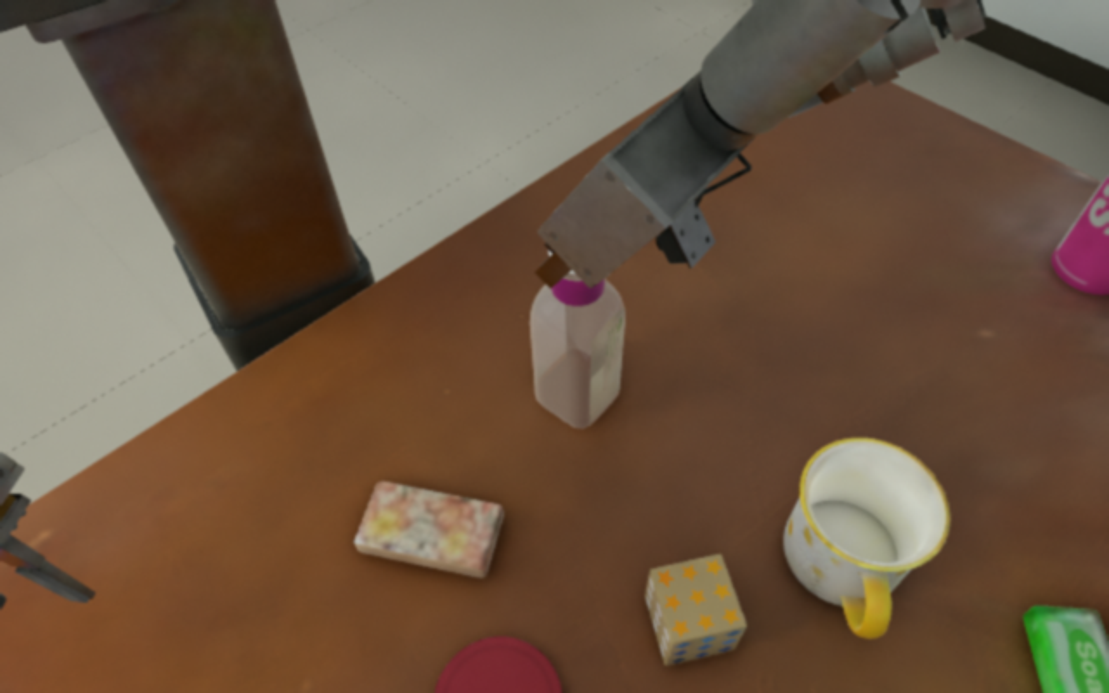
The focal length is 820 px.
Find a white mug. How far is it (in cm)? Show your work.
Position in the image: (853, 534)
Endpoints: (814, 594), (909, 453)
Size in pixels = √((909 - 814)² + (594 - 453)²) = 170 px
True size ≈ 12.3 cm
Depth = focal length × true size / size in pixels = 820 × 12.3 / 170 = 59.3 cm
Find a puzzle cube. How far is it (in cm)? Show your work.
Position in the image: (685, 628)
Endpoints: (683, 561), (707, 656)
Size in pixels = √((707 - 683)² + (656 - 561)²) = 98 px
True size ≈ 7.0 cm
Depth = focal length × true size / size in pixels = 820 × 7.0 / 98 = 58.6 cm
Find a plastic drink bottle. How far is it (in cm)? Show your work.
Position in the image: (577, 366)
Endpoints: (532, 350), (622, 350)
Size in pixels = 622 - 532 = 90 px
True size ≈ 7.1 cm
Depth = focal length × true size / size in pixels = 820 × 7.1 / 90 = 64.7 cm
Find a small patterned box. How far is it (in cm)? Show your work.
Position in the image: (399, 531)
Endpoints: (365, 514), (495, 542)
Size in pixels = √((495 - 365)² + (542 - 514)²) = 133 px
True size ≈ 10.4 cm
Depth = focal length × true size / size in pixels = 820 × 10.4 / 133 = 64.1 cm
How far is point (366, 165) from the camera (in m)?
2.021
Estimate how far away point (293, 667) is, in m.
0.588
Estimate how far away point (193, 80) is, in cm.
58.9
